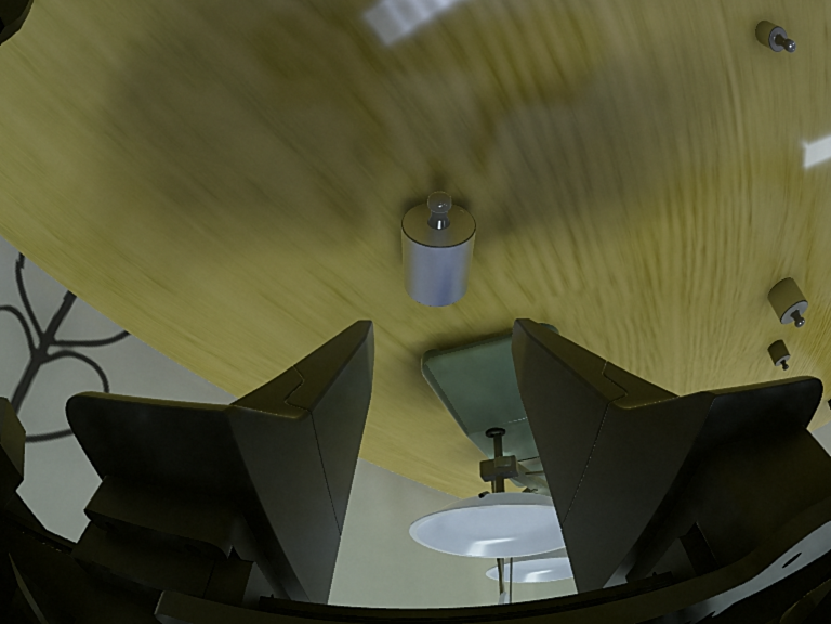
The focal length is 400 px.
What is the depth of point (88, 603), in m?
0.032
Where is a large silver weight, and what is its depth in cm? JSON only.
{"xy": [435, 248], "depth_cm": 11.5}
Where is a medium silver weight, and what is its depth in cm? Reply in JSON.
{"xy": [794, 307], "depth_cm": 14.5}
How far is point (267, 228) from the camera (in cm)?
13.7
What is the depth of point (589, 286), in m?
0.162
